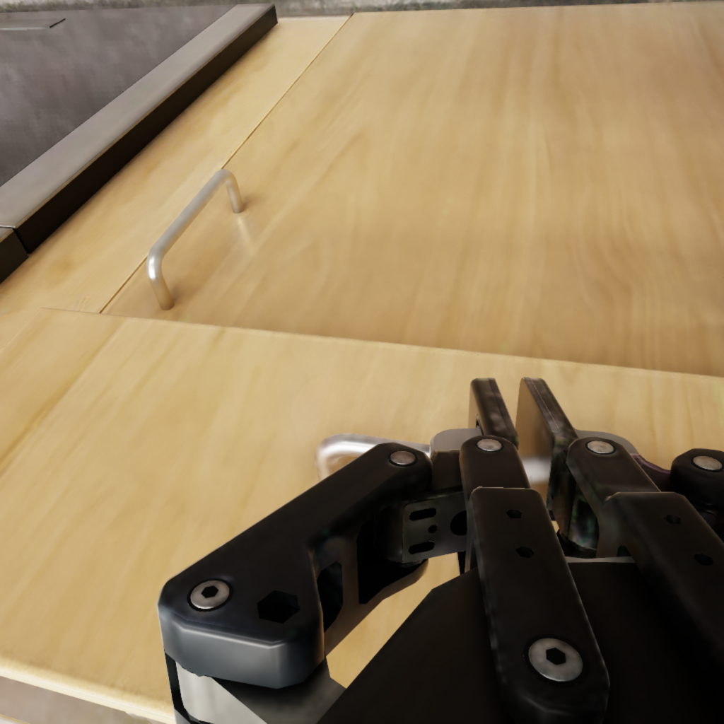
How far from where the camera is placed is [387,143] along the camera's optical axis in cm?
45.2

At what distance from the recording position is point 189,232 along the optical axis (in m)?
0.388

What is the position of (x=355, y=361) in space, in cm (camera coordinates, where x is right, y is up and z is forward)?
(-0.2, 0.0, 24.4)

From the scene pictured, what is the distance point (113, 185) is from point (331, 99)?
0.203m

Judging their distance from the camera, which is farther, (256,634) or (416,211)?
(416,211)

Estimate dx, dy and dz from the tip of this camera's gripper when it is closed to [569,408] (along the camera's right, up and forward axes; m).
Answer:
(0.036, -0.003, 0.048)

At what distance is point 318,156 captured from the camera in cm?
44.7

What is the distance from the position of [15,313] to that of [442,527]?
0.319 m

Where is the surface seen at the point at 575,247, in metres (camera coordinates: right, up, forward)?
(0.121, 0.065, 0.336)

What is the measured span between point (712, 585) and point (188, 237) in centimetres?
36.1

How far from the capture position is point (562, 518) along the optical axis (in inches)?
5.00

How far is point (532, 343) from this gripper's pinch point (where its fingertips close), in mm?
127

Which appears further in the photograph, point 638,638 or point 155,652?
point 155,652

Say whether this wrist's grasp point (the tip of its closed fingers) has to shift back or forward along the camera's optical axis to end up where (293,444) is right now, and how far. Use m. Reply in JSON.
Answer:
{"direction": "forward", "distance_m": 0.049}

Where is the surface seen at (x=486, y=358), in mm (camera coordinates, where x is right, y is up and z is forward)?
(50, 2, 238)

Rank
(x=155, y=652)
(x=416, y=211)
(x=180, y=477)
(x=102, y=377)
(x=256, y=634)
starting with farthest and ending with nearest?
(x=416, y=211) → (x=102, y=377) → (x=180, y=477) → (x=155, y=652) → (x=256, y=634)

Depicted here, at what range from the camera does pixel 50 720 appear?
1.012 ft

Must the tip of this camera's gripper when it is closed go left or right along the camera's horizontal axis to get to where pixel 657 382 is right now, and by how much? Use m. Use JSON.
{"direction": "right", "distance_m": 0.070}

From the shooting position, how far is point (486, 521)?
91 millimetres

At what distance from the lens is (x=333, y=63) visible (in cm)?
58.6

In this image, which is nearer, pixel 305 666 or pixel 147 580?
pixel 305 666

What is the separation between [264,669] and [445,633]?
0.080 ft

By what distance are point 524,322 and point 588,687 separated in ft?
0.806

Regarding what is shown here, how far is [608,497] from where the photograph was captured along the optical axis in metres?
0.103

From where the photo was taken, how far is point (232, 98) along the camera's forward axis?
548 millimetres

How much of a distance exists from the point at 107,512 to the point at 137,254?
217 mm

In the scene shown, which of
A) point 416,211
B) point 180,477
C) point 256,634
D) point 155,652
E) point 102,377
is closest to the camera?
point 256,634
